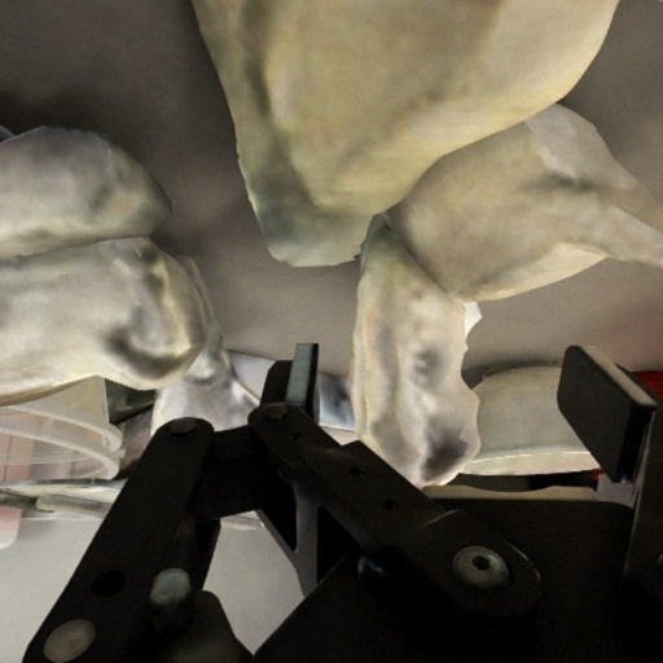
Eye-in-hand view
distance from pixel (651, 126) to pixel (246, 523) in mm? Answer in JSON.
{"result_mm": 388}
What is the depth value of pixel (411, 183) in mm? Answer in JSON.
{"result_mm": 152}
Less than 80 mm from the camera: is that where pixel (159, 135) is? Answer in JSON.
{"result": false}
